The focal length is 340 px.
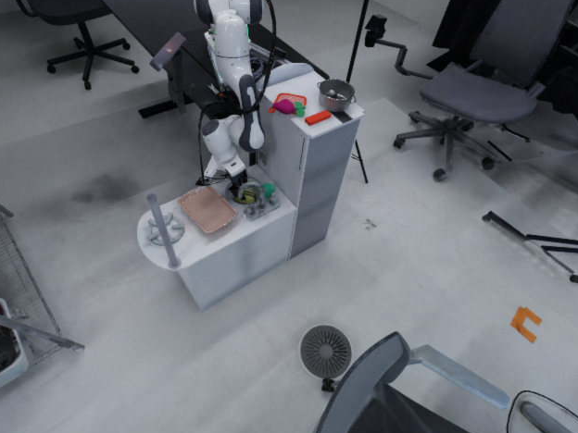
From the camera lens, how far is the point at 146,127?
2307 millimetres

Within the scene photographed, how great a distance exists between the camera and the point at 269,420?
4.383ft

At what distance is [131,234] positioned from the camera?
1.788m

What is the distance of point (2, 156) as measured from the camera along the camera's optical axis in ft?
6.764

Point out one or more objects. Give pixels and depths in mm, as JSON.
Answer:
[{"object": "office chair", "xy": [517, 21], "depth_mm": 1954}, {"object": "steel pot", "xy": [330, 103], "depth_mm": 1163}, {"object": "pink tray", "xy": [209, 209], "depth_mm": 1337}, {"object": "curved panel", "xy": [298, 69], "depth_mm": 1296}, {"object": "pink plush toy", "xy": [283, 107], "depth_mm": 1121}]

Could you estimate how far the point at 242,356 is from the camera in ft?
4.820

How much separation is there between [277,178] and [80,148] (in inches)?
57.39

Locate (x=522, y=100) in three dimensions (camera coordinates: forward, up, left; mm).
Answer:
(1945, 659, -1327)

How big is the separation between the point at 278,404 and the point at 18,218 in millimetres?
1607

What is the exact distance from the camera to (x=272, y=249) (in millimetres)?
1561

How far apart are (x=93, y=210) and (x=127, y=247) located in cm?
32.6

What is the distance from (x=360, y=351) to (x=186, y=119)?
1.838 m

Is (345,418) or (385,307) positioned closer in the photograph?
(345,418)

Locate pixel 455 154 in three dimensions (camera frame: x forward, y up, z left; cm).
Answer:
(235.4, 42.2, -113.9)

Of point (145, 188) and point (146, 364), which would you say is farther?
point (145, 188)

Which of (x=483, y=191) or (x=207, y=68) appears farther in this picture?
(x=483, y=191)

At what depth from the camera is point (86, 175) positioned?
2.012 m

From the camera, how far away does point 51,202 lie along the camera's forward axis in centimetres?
187.8
